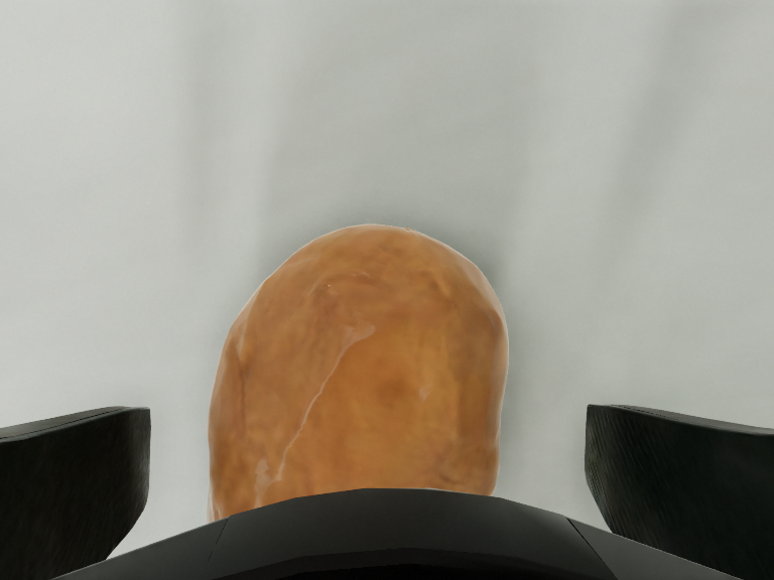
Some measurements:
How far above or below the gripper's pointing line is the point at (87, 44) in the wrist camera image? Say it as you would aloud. up by ten centimetres
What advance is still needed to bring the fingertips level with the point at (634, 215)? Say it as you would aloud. two centimetres
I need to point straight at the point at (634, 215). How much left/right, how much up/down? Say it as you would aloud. right by seven centimetres, up by six centimetres
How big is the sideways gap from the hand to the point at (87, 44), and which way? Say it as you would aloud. left by seven centimetres
